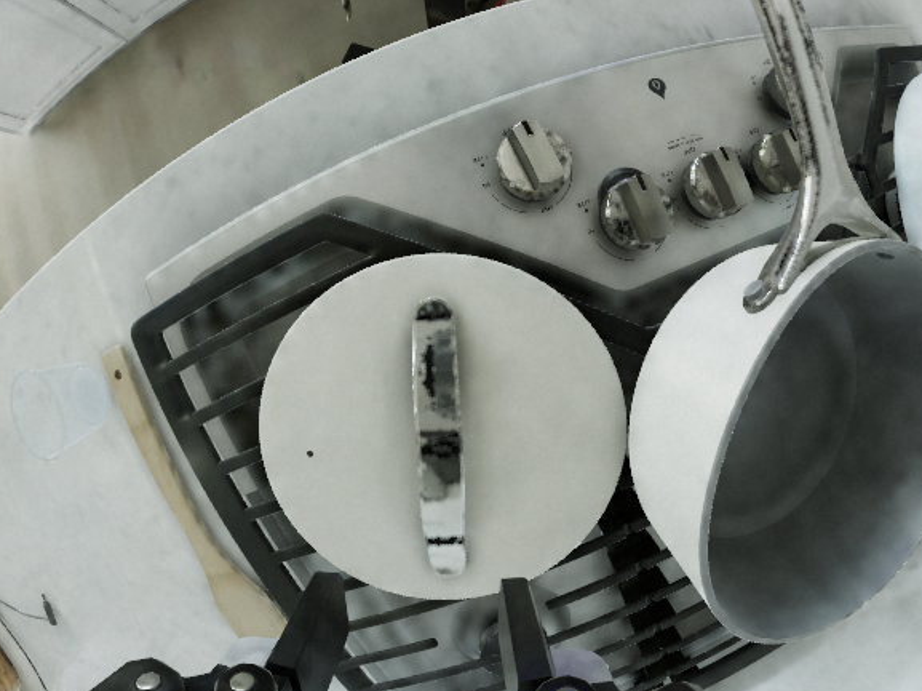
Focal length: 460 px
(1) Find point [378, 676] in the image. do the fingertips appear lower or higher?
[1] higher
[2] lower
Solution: [1]
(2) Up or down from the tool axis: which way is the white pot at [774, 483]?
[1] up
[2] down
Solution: [2]
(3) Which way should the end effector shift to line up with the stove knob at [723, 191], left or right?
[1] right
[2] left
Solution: [1]
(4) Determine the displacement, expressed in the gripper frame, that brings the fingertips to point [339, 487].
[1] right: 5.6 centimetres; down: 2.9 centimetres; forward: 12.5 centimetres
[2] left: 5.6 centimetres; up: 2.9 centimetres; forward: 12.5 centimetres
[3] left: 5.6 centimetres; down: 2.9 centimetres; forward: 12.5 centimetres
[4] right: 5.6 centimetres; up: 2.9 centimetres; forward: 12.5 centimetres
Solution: [3]
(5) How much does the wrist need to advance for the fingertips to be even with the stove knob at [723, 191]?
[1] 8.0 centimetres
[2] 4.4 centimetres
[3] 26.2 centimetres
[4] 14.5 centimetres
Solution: [4]
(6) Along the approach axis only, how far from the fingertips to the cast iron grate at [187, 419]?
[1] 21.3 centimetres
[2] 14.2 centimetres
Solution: [2]
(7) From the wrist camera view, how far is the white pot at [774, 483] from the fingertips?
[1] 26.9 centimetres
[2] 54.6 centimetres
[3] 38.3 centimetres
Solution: [1]
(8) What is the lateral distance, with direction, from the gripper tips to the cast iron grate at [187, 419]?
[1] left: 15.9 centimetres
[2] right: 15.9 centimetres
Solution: [1]
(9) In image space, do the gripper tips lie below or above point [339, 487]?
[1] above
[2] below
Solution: [2]
